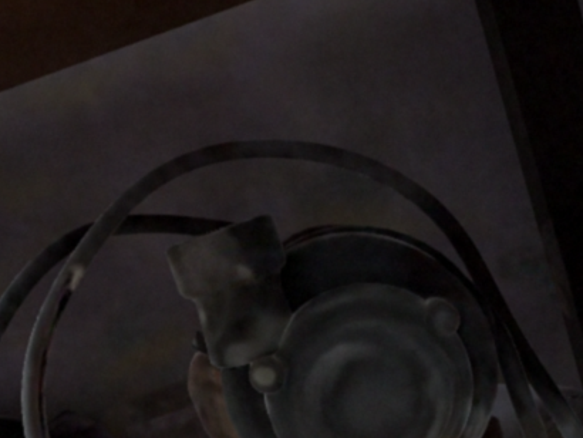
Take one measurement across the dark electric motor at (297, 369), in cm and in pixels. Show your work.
Physical size ~ 17.1 cm
Edge pixels: (187, 388), (493, 337)
Size in pixels = sqrt((493 - 187)**2 + (388 - 337)**2) = 310 px
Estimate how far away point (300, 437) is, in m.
0.34
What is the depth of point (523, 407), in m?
0.34
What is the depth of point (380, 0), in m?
0.65
